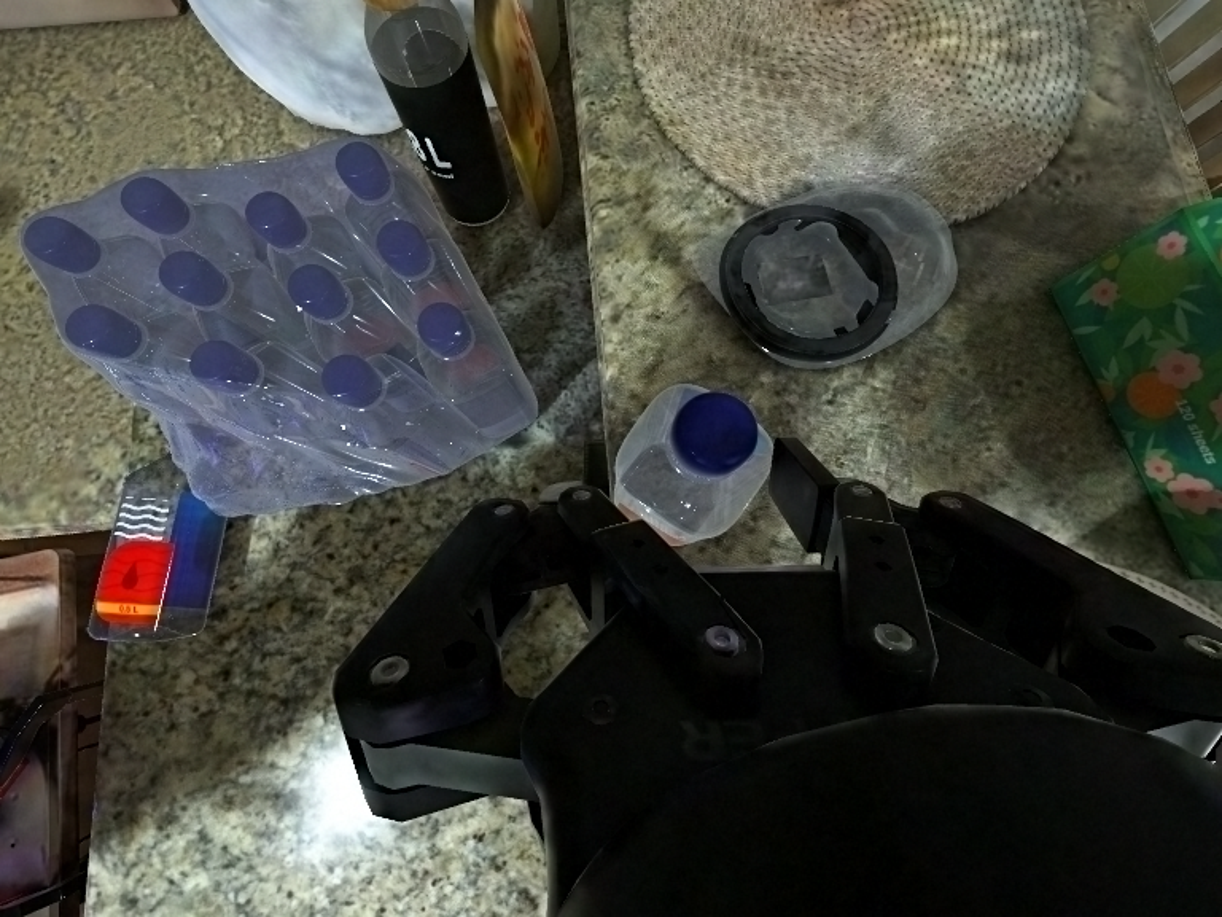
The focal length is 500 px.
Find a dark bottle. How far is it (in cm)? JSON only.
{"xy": [414, 58], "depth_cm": 34.7}
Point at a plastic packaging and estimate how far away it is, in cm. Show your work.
Position in the image: (858, 258)
Edge pixels: (798, 196), (871, 354)
Span in the image = sqrt((871 - 798)**2 + (354 - 196)**2) = 174 px
Physical span ~ 13.3 cm
Depth = focal length * physical span / span in the image = 500 * 13.3 / 174 = 38.2 cm
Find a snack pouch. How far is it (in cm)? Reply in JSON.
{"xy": [532, 123], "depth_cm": 42.5}
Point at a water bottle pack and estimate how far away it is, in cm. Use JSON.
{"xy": [406, 449], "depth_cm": 36.5}
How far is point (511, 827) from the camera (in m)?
0.42
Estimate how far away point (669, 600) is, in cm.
8.1
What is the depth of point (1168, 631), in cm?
7.9
